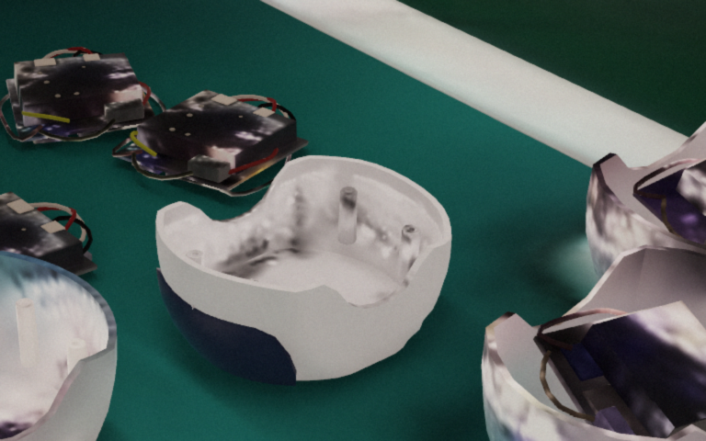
Operator: Depth reading at pixel 310,185? Use a full sentence.
Robot: The photo places pixel 310,185 at a depth of 58.9 cm.
Operator: Say whether the dark wired component seen at 108,100 is located less than 43 cm from the camera that shot this. (yes/no)
Robot: No
Operator: What distance is pixel 688,349 from the camera at? Use a full sentence.
Robot: From the viewpoint of this photo, pixel 688,349 is 49.0 cm away.
Operator: Which of pixel 34,340 and pixel 224,182 is the camera farther from? Use a full sentence.
Robot: From the camera's viewpoint, the farther of pixel 34,340 and pixel 224,182 is pixel 224,182.
Operator: If you stretched a string from the dark wired component seen at 108,100 straight to pixel 310,185, how long would it be? Use a full sentence.
Robot: The vector from the dark wired component seen at 108,100 to pixel 310,185 has a length of 11.7 cm.
Operator: How far does pixel 405,294 lie from the point of view of this shot? Use a full sentence.
Robot: Pixel 405,294 sits 54.0 cm from the camera.
